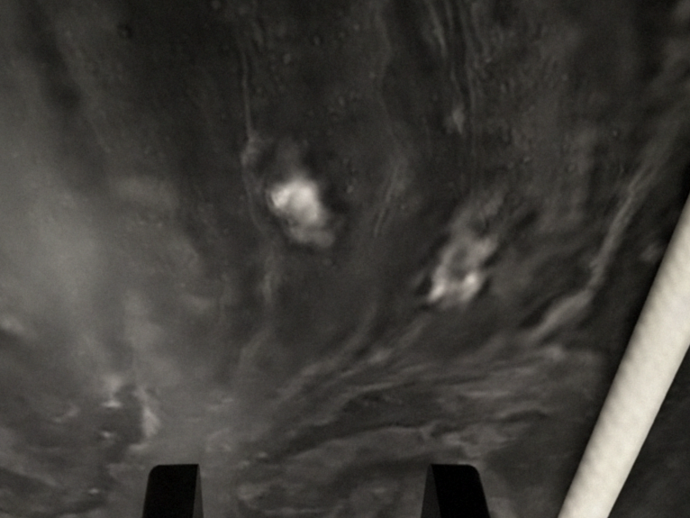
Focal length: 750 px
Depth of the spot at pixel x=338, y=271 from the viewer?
15.0cm

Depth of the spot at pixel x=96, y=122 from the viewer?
12.1cm

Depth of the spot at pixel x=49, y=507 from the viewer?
17.8cm

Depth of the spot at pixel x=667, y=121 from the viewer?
14.3cm

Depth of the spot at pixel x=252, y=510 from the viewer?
19.3cm

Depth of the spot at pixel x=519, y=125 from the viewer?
13.7cm

